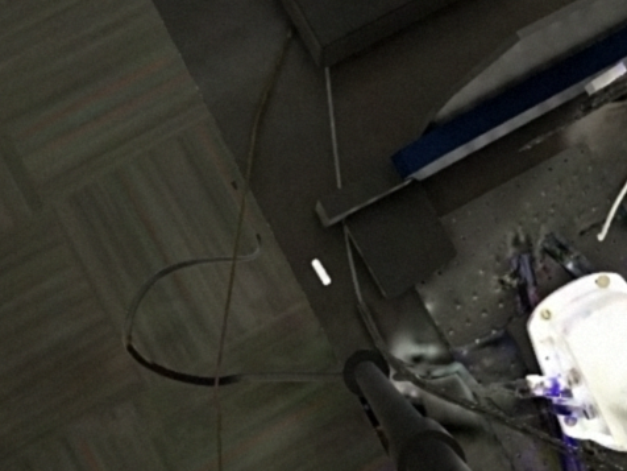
(1) Give me the depth of the small dark box @ (408,251). (in cm) Round it. Use a full sentence.
Solution: The depth of the small dark box @ (408,251) is 83 centimetres.
(2) So how far is the long blue panel @ (484,110) from point (289,116)? (in cm) Round it. Use a full sentence.
Solution: The Euclidean distance from the long blue panel @ (484,110) to point (289,116) measures 29 centimetres.
(3) The small dark box @ (408,251) and point (567,143): distance? (in cm) Round it. Use a full sentence.
Solution: A string stretched from the small dark box @ (408,251) to point (567,143) would measure 28 centimetres.
(4) What's the camera depth reading for the long blue panel @ (484,110)? (in cm) Round it. Use a full sentence.
Solution: Along the camera's viewing axis, the long blue panel @ (484,110) is 71 centimetres out.
(5) Checking: how far is point (567,143) from my camera right now? (in cm) Round it. Use a full sentence.
Solution: From the viewpoint of this photo, point (567,143) is 89 centimetres away.
